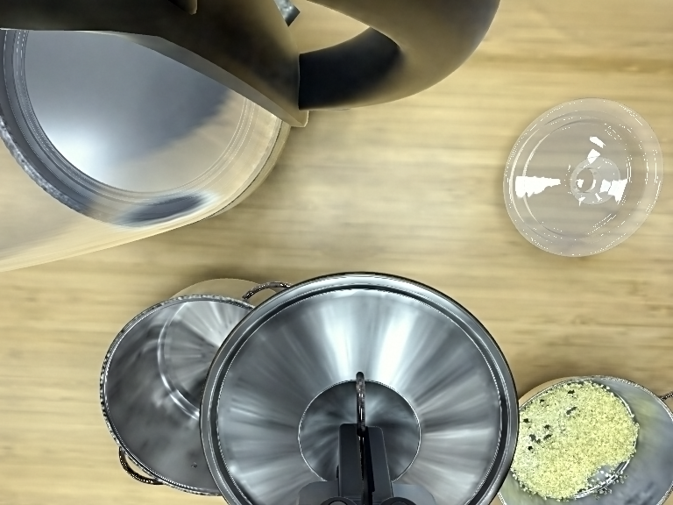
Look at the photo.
Prompt: Is the spot at pixel (323, 277) nearer the camera than the couscous at pixel (585, 405), or is it the reverse?
Response: spot at pixel (323, 277)

Prompt: Tell me the distance from the camera to the spot at pixel (140, 302). Measure in cm. Just the number.
Response: 28.0

Prompt: what is distance of the clear lid at pixel (605, 177) to the camera
Measure in cm. Just the number.
Response: 23.1

Prompt: Judging by depth only, is the spot at pixel (102, 343) nearer to the viewer than the spot at pixel (244, 427)? Return a boolean.
Response: false

Prompt: Tell me which of the silver metal pan at pixel (644, 467) and the spot at pixel (115, 397) is more distant from the lens.
Response: silver metal pan at pixel (644, 467)

Prompt: What's the depth of the spot at pixel (26, 401) in this frame? Measure in cm. Just the number.
Response: 29.6

Prompt: What distance separates the spot at pixel (140, 302) from the couscous at pixel (585, 405)? Measure in cm. Just the number.
Response: 30.5

